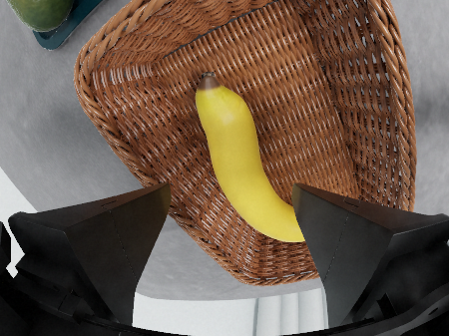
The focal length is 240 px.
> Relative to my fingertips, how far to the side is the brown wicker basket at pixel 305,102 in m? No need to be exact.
0.06 m to the right
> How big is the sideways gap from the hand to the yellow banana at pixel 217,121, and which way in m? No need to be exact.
0.01 m to the left
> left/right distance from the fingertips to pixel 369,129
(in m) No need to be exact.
0.10 m to the right
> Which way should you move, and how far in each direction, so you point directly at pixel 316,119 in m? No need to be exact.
0.07 m to the right; 0.02 m up
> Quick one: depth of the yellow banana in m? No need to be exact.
0.15 m
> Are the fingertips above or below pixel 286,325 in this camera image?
above
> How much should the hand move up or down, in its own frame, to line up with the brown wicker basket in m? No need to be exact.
0.03 m up
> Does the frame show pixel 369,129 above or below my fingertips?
above
